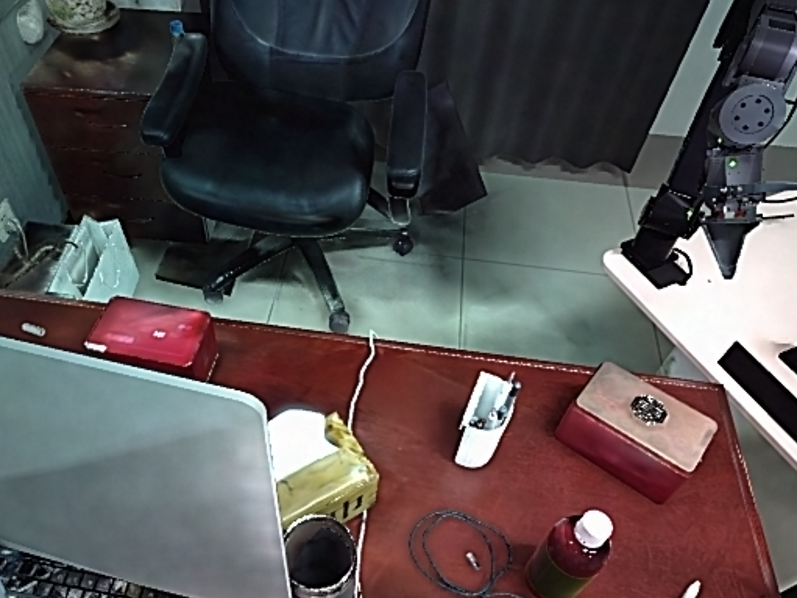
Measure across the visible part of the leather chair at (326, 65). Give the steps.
Physical span ≈ 71.3 cm
Edge pixels: (151, 97), (422, 48)
Apparent span = √((422 - 151)² + (97 - 48)²) = 275 px
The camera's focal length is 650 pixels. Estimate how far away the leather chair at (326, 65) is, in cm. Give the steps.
Distance = focal length × physical span / apparent span = 650 × 71.3 / 275 = 168.5 cm
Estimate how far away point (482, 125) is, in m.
2.223
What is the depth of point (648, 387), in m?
0.830
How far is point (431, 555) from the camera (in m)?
0.785
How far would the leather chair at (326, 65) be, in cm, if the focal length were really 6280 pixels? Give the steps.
Distance = focal length × physical span / apparent span = 6280 × 71.3 / 275 = 1628.2 cm
